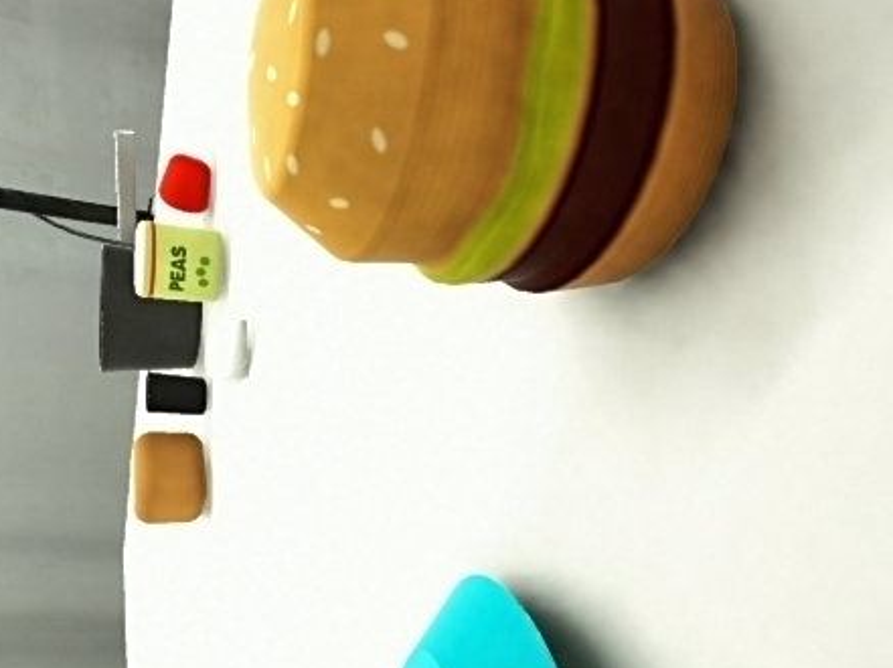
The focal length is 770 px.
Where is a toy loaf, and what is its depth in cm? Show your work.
Pixel: (158, 488)
Edge pixels: (169, 431), (169, 523)
Size in the image = 523 - 431 = 92 px
Physical size ≈ 6.4 cm
Depth = focal length × physical size / size in the image = 770 × 6.4 / 92 = 53.6 cm
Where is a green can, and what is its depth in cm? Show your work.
Pixel: (163, 249)
Edge pixels: (136, 258), (224, 265)
Size in the image = √((224 - 136)² + (265 - 258)²) = 88 px
Physical size ≈ 5.1 cm
Depth = focal length × physical size / size in the image = 770 × 5.1 / 88 = 44.6 cm
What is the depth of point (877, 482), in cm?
8.7
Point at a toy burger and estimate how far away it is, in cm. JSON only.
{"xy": [375, 5], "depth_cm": 8.7}
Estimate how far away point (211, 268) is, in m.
0.475
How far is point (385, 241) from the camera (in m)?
0.103
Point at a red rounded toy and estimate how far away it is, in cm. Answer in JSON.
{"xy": [183, 191], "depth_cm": 52.2}
